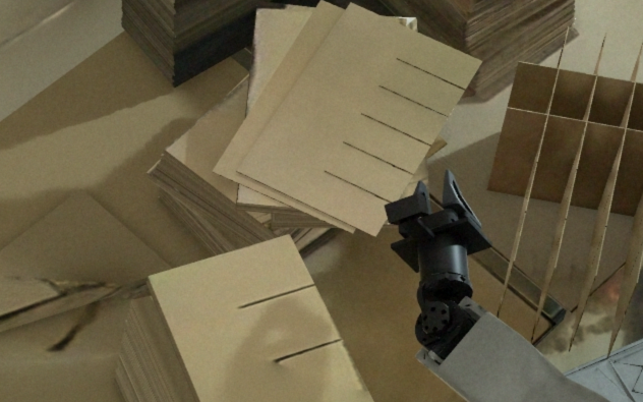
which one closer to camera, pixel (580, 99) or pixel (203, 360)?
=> Pixel (203, 360)
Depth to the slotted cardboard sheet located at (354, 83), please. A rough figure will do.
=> 2.5 metres
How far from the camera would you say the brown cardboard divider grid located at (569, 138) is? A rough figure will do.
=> 2.6 metres
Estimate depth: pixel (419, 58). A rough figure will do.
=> 2.6 metres
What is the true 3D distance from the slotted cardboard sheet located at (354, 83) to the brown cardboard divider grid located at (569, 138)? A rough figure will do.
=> 0.3 metres
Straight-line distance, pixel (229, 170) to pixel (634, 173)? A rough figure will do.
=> 0.6 metres
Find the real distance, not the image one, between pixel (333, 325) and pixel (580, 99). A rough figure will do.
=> 0.5 metres
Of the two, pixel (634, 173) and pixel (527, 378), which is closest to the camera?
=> Pixel (527, 378)
